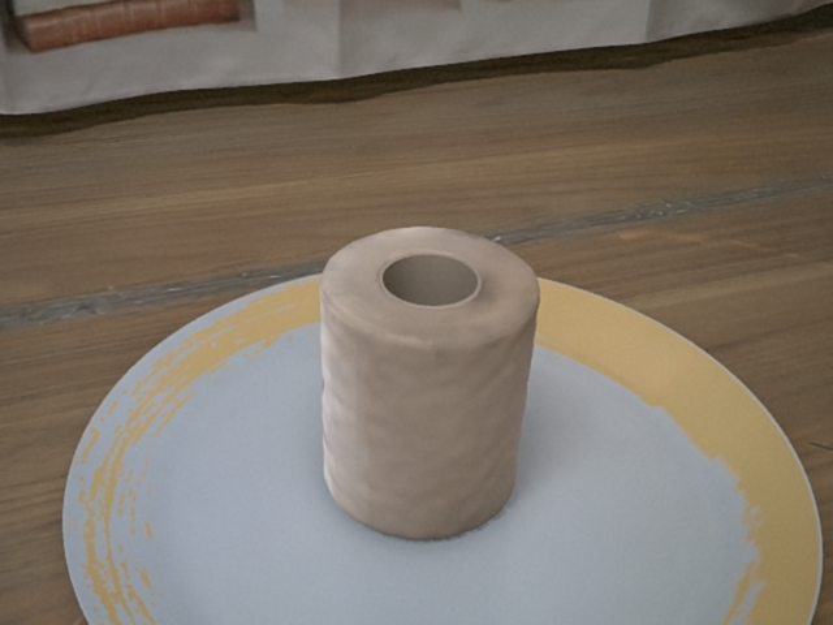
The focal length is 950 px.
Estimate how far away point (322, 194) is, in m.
0.542
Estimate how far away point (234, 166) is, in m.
0.568
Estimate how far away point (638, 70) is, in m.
0.731
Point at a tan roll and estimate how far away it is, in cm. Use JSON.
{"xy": [410, 399], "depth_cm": 29.1}
